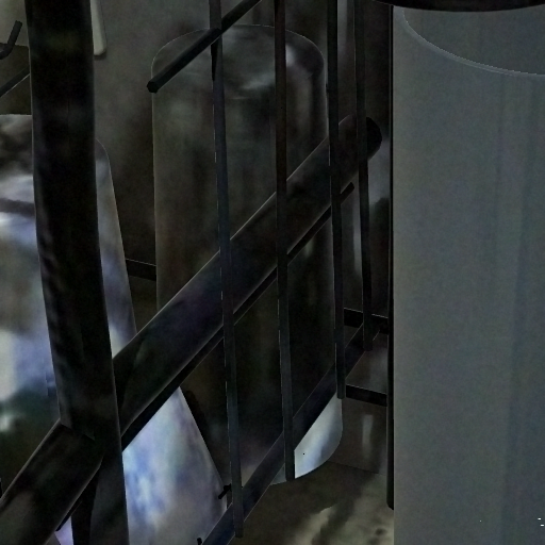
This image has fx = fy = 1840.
Depth reading at point (163, 504), in millimeters? 534 millimetres from the camera.
Depth reading at the dish rack @ (71, 294), in millimeters? 394 millimetres from the camera.
Depth reading at point (273, 453), in millimeters? 533 millimetres from the camera.
Depth reading at point (1, 539), in millimeters? 390 millimetres from the camera.
Depth reading at point (174, 213), in millimeters? 561 millimetres from the camera.
Depth reading at point (259, 336), in millimeters? 572 millimetres from the camera.
What distance is there between point (273, 453) and the dish rack @ (71, 294), in millimeters? Estimated: 154 millimetres.
